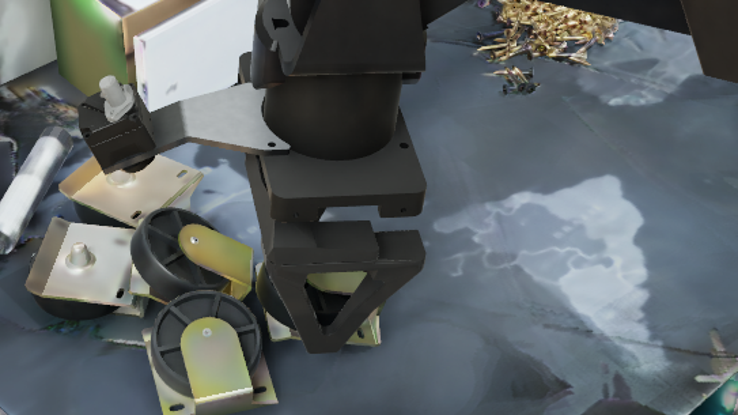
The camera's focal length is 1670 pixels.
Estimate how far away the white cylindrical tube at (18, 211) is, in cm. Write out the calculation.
Real span ~ 1.7 cm
Endpoints: (1, 201), (31, 218)
Span in the image = sqrt((31 - 1)**2 + (218 - 201)**2) = 34 px
Distance = focal length * real span / span in the image = 1670 * 1.7 / 34 = 83.5 cm
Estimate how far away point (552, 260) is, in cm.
82.1
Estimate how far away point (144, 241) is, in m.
0.768
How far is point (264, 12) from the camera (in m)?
0.681
